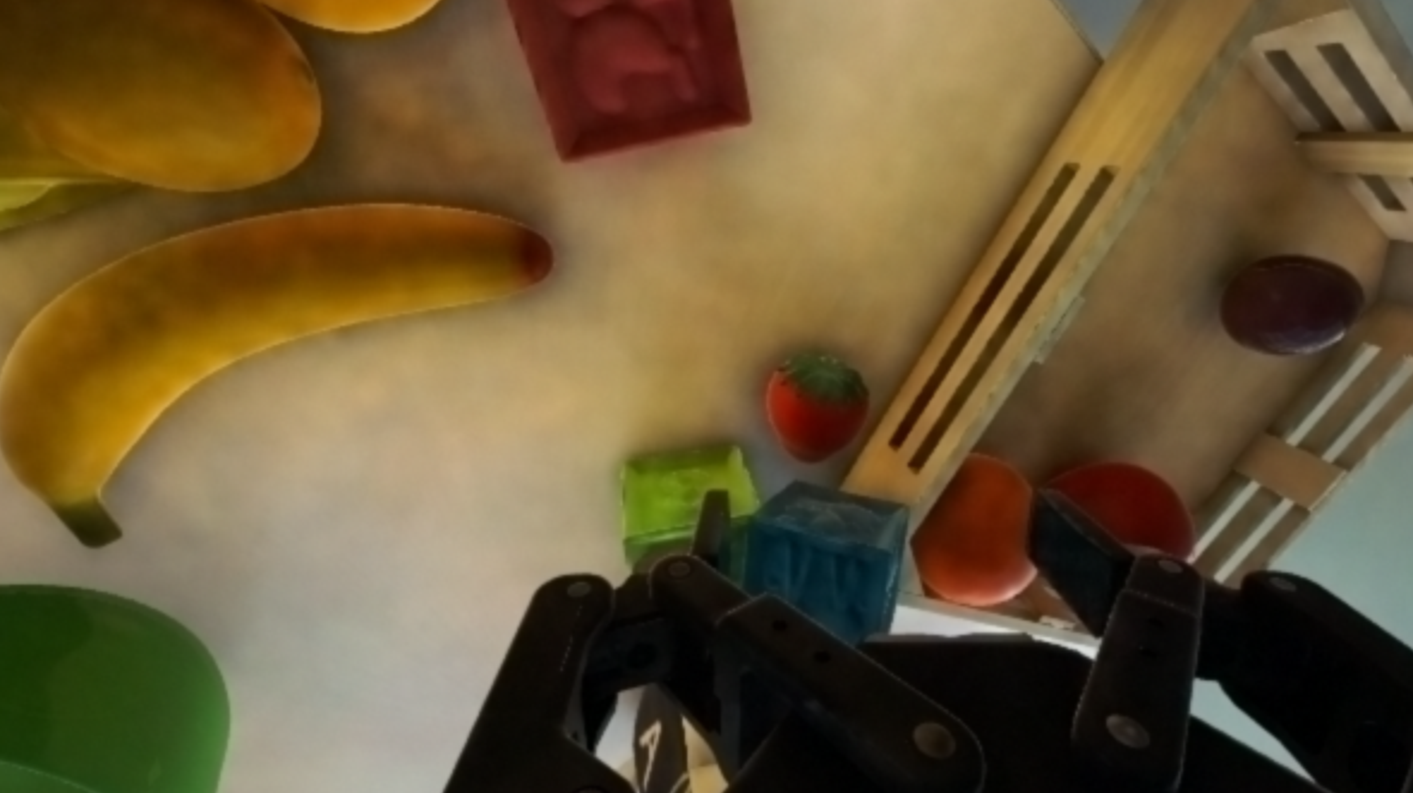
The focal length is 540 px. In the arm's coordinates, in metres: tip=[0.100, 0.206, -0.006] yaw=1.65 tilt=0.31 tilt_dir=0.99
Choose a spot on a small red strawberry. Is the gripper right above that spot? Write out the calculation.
Small red strawberry: pixel (827, 415)
Where the gripper would land: (816, 416)
Error right in the image ≈ 0.004 m
Error up in the image ≈ 0.001 m
Image right, in the arm's axes = (cos(yaw), sin(yaw)) = (cos(1.65), sin(1.65)) = (-0.079, 0.997)
Image up, in the arm's axes = (-sin(yaw), cos(yaw)) = (-0.997, -0.079)
Move = error right × image right + error up × image up = 0.004 × (-0.079, 0.997) + 0.001 × (-0.997, -0.079) = (-0.001, 0.004) m
Goal = tip + move = (0.100, 0.206) + (-0.001, 0.004) = (0.099, 0.210) m
Distance to move = √((-0.001)² + 0.004²) = 0.004 m
Lined up (within 0.02 m)? 0.004 < 0.02, so yes
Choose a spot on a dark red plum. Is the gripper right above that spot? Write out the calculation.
Dark red plum: pixel (1280, 286)
Where the gripper would land: (816, 416)
Error right in the image ≈ 0.237 m
Error up in the image ≈ 0.037 m
Image right, in the arm's axes = (cos(yaw), sin(yaw)) = (cos(1.65), sin(1.65)) = (-0.079, 0.997)
Image up, in the arm's axes = (-sin(yaw), cos(yaw)) = (-0.997, -0.079)
Move = error right × image right + error up × image up = 0.237 × (-0.079, 0.997) + 0.037 × (-0.997, -0.079) = (-0.056, 0.233) m
Goal = tip + move = (0.100, 0.206) + (-0.056, 0.233) = (0.044, 0.439) m
Distance to move = √((-0.056)² + 0.233²) = 0.240 m
Lined up (within 0.02 m)? 0.240 ≥ 0.02, so no
